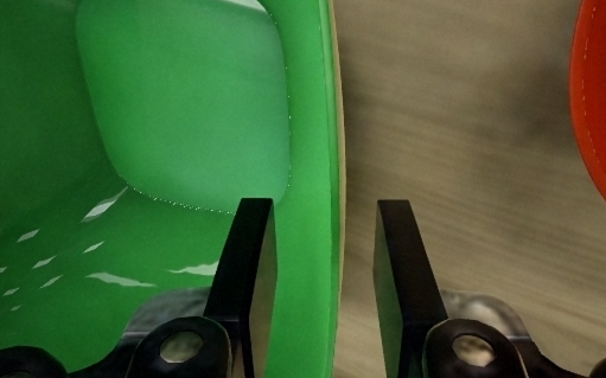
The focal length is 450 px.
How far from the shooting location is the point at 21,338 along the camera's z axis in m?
0.207

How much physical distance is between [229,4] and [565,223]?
15.3 centimetres

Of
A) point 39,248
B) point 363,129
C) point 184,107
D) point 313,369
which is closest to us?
point 313,369

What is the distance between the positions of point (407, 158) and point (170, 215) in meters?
0.123

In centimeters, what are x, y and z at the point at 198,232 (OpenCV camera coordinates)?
(-5.1, 2.1, 22.3)

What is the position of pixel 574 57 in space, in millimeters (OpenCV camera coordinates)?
(44, -21, 71)

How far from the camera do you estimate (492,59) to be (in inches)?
5.97

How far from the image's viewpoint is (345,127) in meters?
0.184

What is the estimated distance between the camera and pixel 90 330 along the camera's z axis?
8.20 inches

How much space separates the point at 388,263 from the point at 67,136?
19.9 cm

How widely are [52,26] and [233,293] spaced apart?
0.617 ft

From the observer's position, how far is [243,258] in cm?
7.7

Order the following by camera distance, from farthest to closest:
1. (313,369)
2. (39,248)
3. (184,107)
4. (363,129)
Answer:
1. (39,248)
2. (184,107)
3. (363,129)
4. (313,369)

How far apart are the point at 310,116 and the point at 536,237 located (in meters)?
0.101

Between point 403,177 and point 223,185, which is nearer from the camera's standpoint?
point 403,177

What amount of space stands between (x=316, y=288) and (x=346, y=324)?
0.234 feet

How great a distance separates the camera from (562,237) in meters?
0.170

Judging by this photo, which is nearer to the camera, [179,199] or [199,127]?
[199,127]

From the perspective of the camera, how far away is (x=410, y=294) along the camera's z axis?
0.224ft

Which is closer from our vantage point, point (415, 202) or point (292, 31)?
point (292, 31)

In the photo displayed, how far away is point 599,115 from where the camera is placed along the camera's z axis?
0.084 m

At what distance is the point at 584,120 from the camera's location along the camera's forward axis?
7.5 cm

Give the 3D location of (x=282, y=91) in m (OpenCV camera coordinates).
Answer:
(-0.008, -0.039, 0.181)
